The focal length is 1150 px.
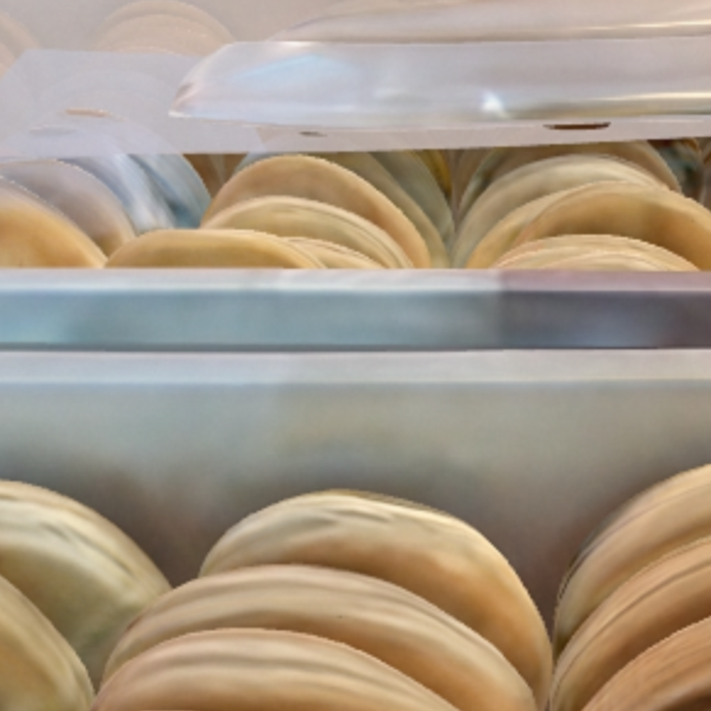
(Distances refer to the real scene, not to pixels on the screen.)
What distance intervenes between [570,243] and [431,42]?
0.18m

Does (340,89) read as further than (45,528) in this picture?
Yes

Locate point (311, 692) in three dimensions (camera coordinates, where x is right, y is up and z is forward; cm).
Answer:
(-0.9, -6.6, 21.9)

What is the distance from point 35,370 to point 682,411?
0.16m

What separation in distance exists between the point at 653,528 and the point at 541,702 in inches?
2.17

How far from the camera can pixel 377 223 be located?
0.45m

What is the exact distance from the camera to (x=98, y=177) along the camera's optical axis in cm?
45.8

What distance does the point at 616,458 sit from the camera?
0.934ft

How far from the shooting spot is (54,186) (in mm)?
439

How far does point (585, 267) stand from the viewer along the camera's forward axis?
34.4 cm

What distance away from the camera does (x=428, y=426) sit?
0.28m

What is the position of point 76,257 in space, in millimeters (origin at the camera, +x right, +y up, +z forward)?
(-101, 35, 425)

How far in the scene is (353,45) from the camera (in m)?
0.53

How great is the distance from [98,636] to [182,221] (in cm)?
24.4

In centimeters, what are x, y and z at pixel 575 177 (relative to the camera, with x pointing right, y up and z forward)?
(8.2, 6.5, 44.6)

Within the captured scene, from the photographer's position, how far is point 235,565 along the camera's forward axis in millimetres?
267

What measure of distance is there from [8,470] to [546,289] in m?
0.15

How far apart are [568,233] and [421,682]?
0.685 feet

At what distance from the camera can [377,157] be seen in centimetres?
48.1
